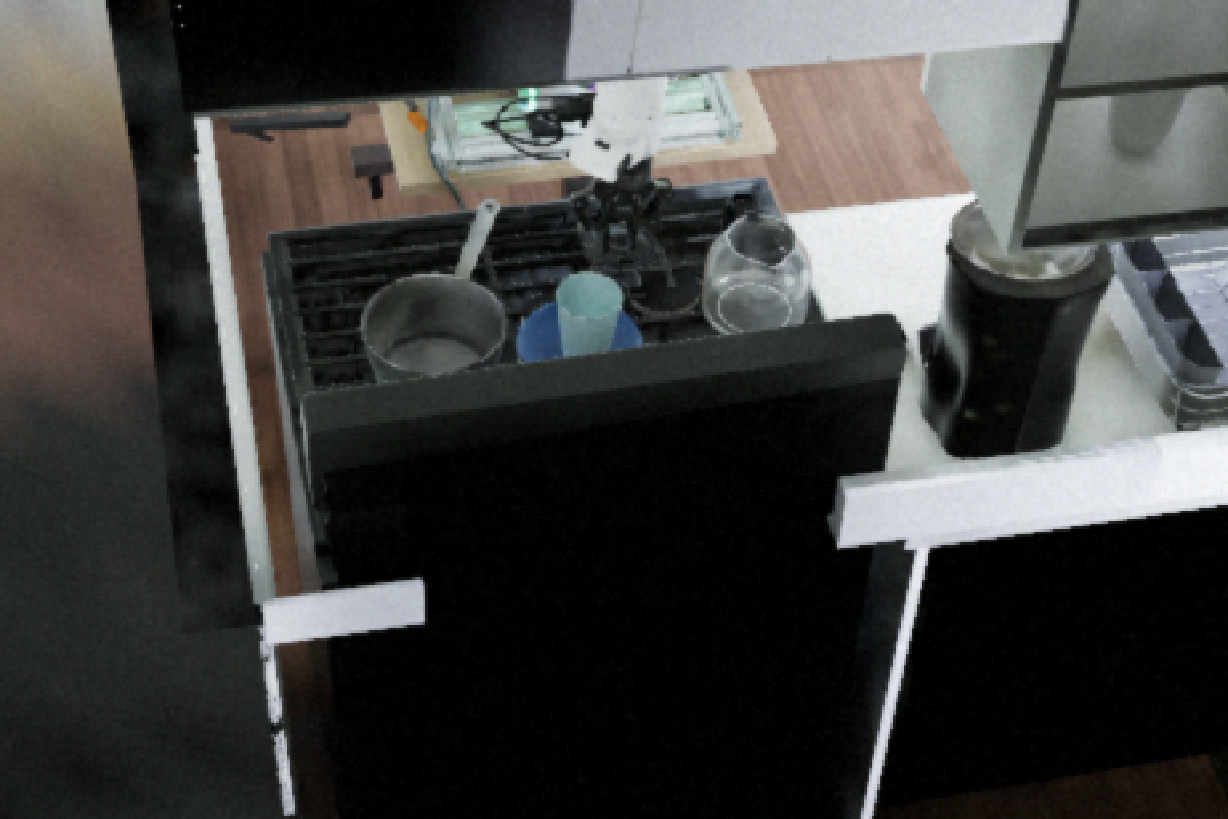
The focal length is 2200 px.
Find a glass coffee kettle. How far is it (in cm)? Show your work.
Pixel: (742, 261)
Endpoints: (707, 260), (813, 274)
Span in pixels = √((813 − 707)² + (274 − 260)²) = 107 px
Actual span ≈ 14.8 cm
Distance from the camera = focal length × actual span ÷ span in pixels = 2200 × 14.8 ÷ 107 = 304.3 cm
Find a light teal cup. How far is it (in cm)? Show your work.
Pixel: (594, 307)
Endpoints: (558, 316), (621, 307)
Span in pixels = √((621 − 558)² + (316 − 307)²) = 64 px
Actual span ≈ 8.3 cm
Distance from the camera = focal length × actual span ÷ span in pixels = 2200 × 8.3 ÷ 64 = 285.3 cm
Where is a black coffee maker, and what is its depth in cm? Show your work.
Pixel: (1037, 328)
Endpoints: (935, 321), (1078, 366)
Span in pixels = √((1078 − 935)² + (366 − 321)²) = 150 px
Actual span ≈ 19.8 cm
Distance from the camera = focal length × actual span ÷ span in pixels = 2200 × 19.8 ÷ 150 = 290.4 cm
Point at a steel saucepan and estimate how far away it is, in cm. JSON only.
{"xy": [405, 312], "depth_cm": 300.6}
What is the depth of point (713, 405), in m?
2.746
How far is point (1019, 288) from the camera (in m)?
2.763
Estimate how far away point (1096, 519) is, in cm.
297.8
